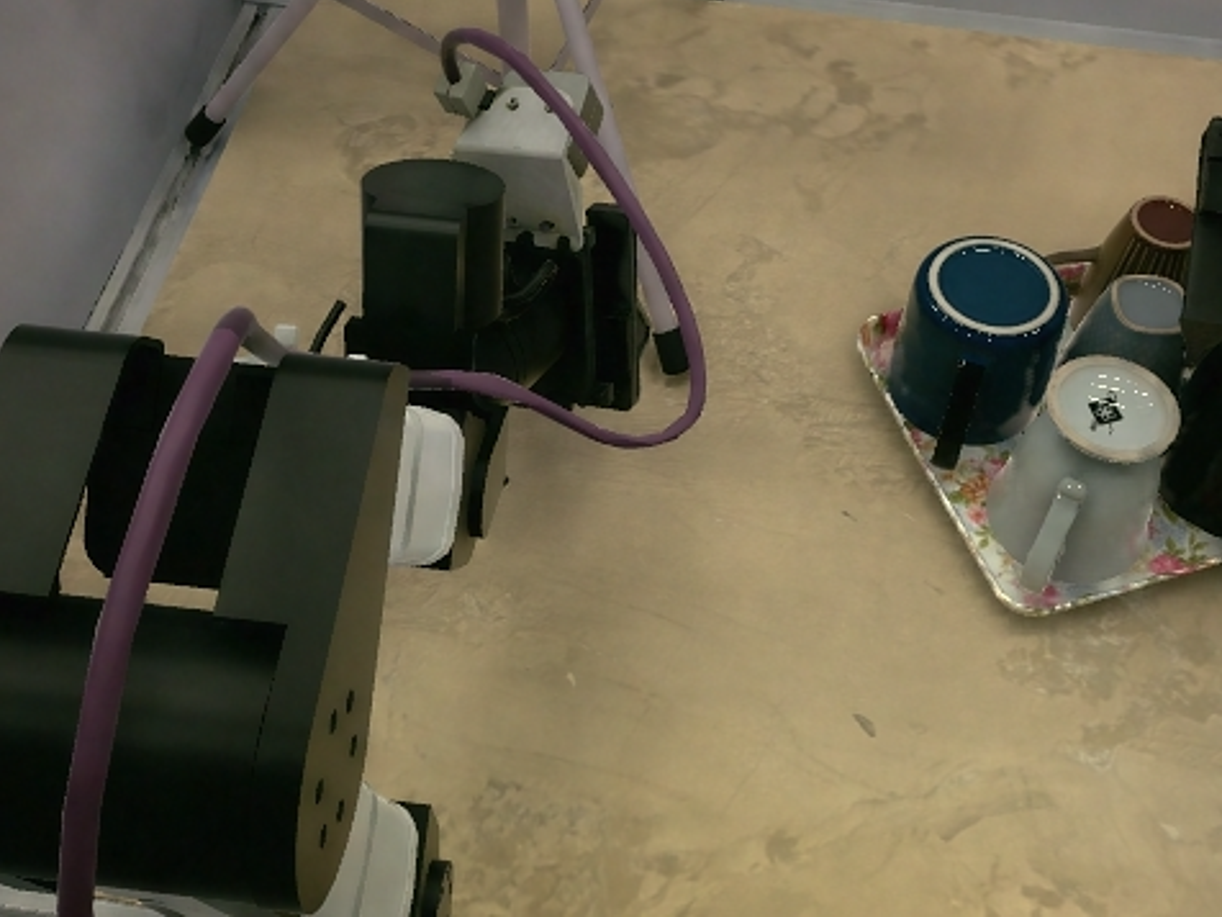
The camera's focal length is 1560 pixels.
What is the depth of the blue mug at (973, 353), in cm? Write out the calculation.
Real size ≈ 13.3 cm
Edge pixels: (937, 469), (1009, 239)
Size in pixels = √((1009 − 937)² + (469 − 239)²) = 241 px
Distance from the camera = focal length × real size / size in pixels = 1560 × 13.3 / 241 = 86.1 cm
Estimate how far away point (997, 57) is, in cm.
109.8
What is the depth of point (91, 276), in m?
0.987
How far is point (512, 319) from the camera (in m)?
0.674
